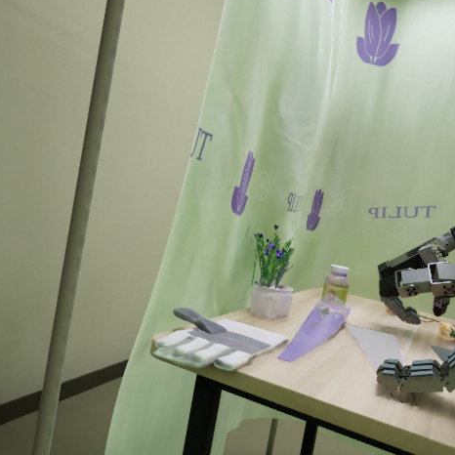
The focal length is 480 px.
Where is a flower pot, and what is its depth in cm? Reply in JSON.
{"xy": [265, 295], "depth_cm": 103.5}
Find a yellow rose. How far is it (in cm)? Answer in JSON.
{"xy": [448, 334], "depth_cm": 114.3}
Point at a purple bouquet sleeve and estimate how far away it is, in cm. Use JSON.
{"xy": [325, 326], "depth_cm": 97.4}
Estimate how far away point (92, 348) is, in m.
2.207
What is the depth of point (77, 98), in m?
1.859
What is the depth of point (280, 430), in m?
2.162
